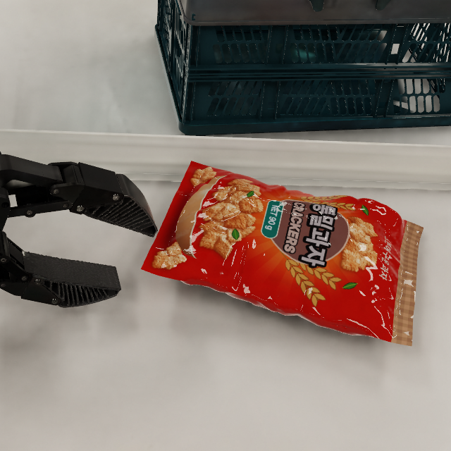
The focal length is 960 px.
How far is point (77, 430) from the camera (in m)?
0.678
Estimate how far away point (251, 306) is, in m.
0.785
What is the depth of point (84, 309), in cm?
76.6
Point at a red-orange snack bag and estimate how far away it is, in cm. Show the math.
Pixel: (338, 275)
Opposite edges: (167, 211), (416, 283)
Size in pixels = sqrt((416 - 167)**2 + (283 - 211)**2) = 259 px
True size ~ 21.4 cm
Depth = focal length * true size / size in pixels = 960 * 21.4 / 259 = 79.3 cm
